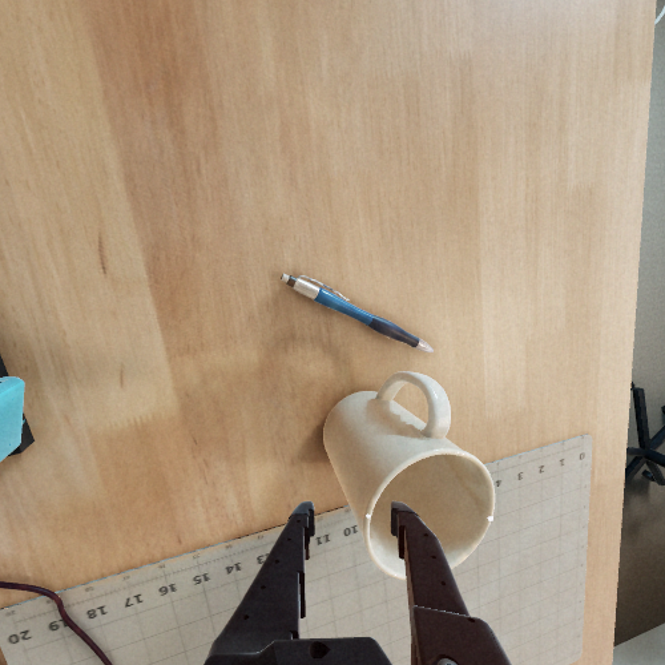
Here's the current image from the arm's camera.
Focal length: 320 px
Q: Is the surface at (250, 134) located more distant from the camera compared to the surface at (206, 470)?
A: no
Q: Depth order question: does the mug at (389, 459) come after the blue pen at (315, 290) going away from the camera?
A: no
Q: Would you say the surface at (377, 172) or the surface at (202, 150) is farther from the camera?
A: The surface at (377, 172) sits farther back.
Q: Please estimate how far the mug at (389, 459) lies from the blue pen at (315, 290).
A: Somewhere around 11.7 cm.
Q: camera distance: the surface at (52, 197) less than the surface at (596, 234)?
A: yes
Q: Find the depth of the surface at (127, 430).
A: Estimated at 21.7 cm.
